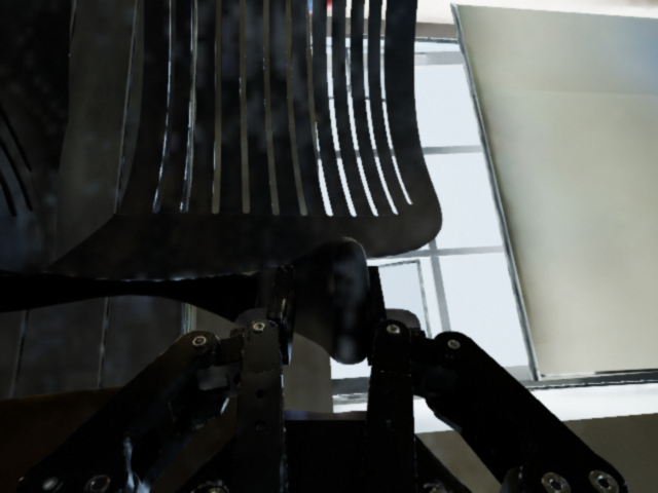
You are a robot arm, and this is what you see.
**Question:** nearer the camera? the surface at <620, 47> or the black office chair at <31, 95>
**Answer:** The closer one is the black office chair at <31, 95>.

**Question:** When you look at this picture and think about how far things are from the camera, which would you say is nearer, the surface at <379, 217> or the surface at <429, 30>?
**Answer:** The surface at <379, 217> is the nearer one.

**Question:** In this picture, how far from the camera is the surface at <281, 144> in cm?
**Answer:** Around 39.8 cm.

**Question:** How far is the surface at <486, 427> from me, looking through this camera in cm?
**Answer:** That's 11.0 cm.

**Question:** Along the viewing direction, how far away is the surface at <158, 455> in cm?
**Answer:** Maybe 11.1 cm.

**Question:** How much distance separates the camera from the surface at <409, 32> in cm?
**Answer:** Somewhere near 51.5 cm.

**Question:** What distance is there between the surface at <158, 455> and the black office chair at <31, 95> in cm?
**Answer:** The distance is about 43.4 cm.

